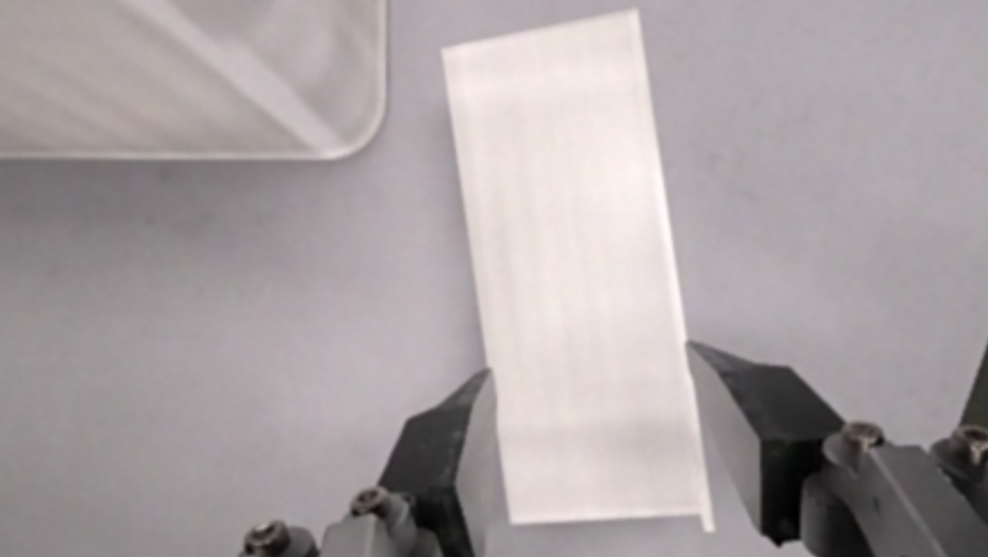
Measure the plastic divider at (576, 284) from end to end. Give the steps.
True span ≈ 13.1 cm
Endpoints: (539, 27), (611, 517)
Span in the image = √((611 - 539)² + (517 - 27)²) = 495 px
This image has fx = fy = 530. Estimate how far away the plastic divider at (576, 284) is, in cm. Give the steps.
Depth = focal length · true span / span in the image = 530 · 13.1 / 495 = 14.0 cm
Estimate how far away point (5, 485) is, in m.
0.164
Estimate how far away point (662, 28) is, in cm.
16.2
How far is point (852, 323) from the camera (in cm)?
16.3
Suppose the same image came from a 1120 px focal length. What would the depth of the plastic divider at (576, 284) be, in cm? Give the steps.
Depth = focal length · true span / span in the image = 1120 · 13.1 / 495 = 29.6 cm
